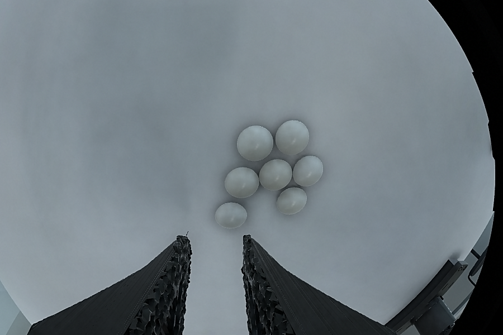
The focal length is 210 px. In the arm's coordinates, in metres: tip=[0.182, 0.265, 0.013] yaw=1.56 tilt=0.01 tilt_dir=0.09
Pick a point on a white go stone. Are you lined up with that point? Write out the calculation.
White go stone: pixel (231, 218)
Going straight down, the gripper lands at: (216, 219)
Gap right in the image ≈ 0.007 m
Gap up in the image ≈ 0.006 m
Image right, in the arm's axes = (cos(yaw), sin(yaw)) = (cos(1.56), sin(1.56)) = (0.011, 1.000)
Image up, in the arm's axes = (-sin(yaw), cos(yaw)) = (-1.000, 0.011)
Move = gap right × image right + gap up × image up = 0.007 × (0.011, 1.000) + 0.006 × (-1.000, 0.011) = (-0.006, 0.007) m
New position = tip + move = (0.182, 0.265) + (-0.006, 0.007) = (0.176, 0.272) m
Distance to move = √((-0.006)² + 0.007²) = 0.009 m
Lined up (within 0.02 m)? 0.009 < 0.02, so yes
